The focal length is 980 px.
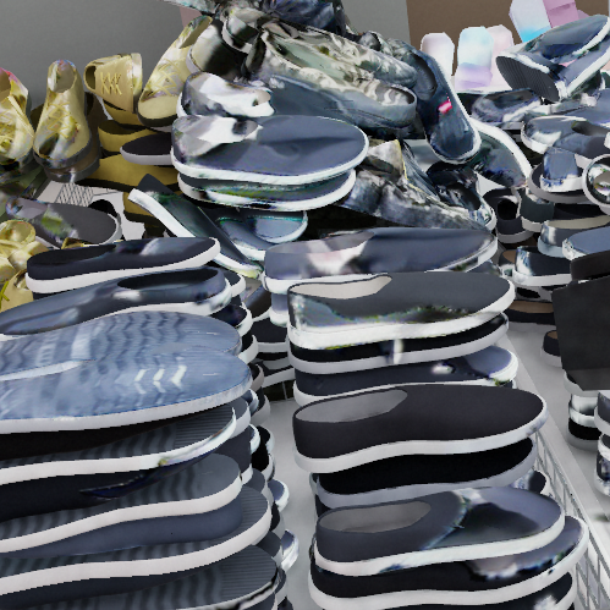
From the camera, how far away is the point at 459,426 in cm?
99.5

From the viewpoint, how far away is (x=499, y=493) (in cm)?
94.8

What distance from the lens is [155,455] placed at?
0.827 m

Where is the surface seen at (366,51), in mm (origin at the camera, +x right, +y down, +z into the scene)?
(101, -413, 1615)

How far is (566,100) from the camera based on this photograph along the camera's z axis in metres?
1.804

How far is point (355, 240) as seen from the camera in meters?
1.239

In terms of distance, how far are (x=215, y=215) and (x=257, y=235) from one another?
0.090m

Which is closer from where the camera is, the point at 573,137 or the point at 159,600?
the point at 159,600

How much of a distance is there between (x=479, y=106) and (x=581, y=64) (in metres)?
0.240

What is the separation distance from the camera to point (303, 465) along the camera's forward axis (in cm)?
101.4

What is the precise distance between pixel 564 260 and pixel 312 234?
58.9 cm

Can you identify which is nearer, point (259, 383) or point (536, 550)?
point (536, 550)

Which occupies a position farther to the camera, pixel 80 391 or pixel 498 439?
pixel 498 439

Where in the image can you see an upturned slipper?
(42, 421)

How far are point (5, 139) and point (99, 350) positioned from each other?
0.964 meters

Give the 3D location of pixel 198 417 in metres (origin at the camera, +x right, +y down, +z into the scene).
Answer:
(-0.092, 0.098, 0.870)

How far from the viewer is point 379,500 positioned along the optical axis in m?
1.032

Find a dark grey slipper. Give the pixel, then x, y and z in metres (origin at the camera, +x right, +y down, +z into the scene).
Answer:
(363, 311), at (0.065, 0.007, 1.076)

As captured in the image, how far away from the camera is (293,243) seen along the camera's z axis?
1.234 meters
